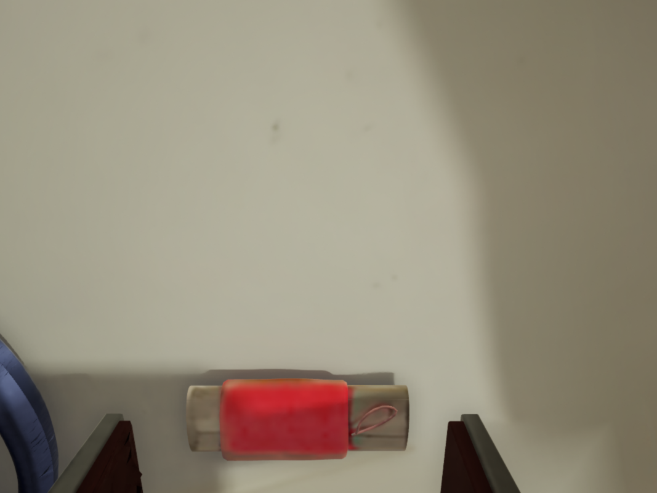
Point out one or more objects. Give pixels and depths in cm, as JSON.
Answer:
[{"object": "blue handled scissors", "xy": [34, 472], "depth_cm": 10.6}]

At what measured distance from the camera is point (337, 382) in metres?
0.108

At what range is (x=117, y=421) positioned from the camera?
0.311ft

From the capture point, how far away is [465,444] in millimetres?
90

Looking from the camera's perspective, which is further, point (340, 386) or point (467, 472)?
point (340, 386)

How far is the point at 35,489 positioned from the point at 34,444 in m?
0.013

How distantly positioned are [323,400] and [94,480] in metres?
0.047

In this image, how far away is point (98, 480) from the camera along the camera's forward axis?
3.22 inches

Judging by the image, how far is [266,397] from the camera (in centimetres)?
10.6

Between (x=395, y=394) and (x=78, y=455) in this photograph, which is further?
(x=395, y=394)

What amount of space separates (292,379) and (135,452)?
0.120ft

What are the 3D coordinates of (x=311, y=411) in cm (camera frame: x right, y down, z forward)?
(-0.4, 3.8, 10.5)

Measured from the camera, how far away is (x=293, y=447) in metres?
0.108

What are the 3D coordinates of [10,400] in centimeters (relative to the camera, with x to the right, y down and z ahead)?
(-6.9, 3.3, 9.9)

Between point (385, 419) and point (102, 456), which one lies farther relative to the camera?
point (385, 419)

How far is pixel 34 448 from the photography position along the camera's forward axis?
0.105 metres

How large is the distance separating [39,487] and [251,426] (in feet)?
0.175

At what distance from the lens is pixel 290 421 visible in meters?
0.105
